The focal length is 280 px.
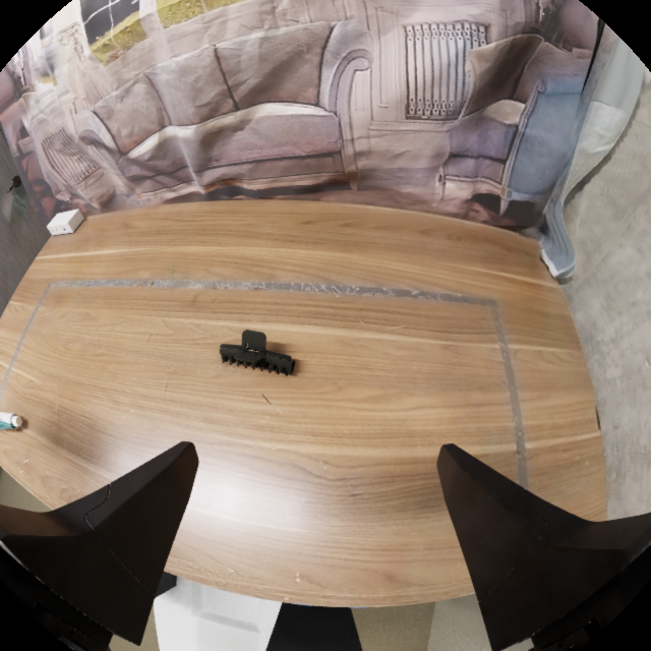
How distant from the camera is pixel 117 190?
60.1 centimetres

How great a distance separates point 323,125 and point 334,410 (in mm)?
471

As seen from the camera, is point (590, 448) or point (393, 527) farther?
point (590, 448)

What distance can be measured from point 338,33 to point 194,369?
1.928 feet

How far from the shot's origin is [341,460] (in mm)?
332

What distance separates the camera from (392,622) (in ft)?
2.28

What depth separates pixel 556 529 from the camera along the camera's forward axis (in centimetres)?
3.6

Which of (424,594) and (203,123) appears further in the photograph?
(203,123)

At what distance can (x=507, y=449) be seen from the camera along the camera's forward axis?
0.33 m

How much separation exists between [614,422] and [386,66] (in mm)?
735

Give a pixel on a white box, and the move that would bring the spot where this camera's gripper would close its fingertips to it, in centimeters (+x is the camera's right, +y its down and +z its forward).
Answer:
[68, 223], offset (-74.8, -34.5, 46.3)

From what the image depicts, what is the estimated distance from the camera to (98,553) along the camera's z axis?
0.03 metres

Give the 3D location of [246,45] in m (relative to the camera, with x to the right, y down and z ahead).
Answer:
(-0.126, -0.447, 0.283)

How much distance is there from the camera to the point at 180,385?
37.6 centimetres

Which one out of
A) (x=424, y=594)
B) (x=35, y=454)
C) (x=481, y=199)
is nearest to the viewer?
(x=424, y=594)

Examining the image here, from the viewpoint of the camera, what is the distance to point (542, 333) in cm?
43.4

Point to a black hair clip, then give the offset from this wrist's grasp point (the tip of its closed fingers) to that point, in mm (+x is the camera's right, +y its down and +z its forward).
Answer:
(249, 346), offset (-97, -18, 279)

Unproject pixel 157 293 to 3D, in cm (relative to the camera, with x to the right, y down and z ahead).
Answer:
(-31.3, -6.0, 46.3)

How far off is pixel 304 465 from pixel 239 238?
0.43 m
